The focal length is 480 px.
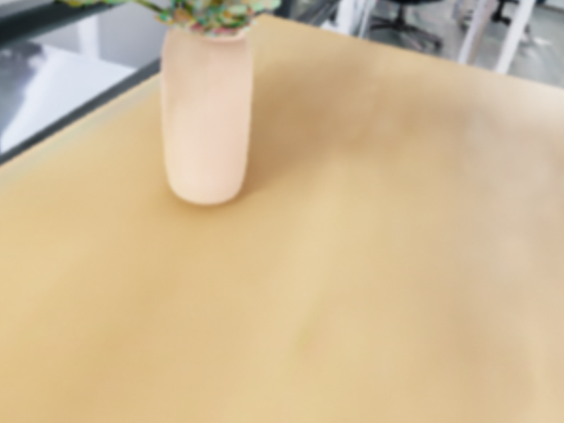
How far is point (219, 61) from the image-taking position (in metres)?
0.28

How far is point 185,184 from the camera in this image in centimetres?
33.0

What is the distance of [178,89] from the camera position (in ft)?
0.95

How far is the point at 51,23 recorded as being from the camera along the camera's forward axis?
0.56m

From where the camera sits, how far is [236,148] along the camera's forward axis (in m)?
0.32

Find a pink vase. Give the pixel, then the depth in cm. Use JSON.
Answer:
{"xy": [204, 93], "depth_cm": 28.7}

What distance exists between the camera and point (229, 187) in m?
0.34

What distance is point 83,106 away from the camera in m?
0.71
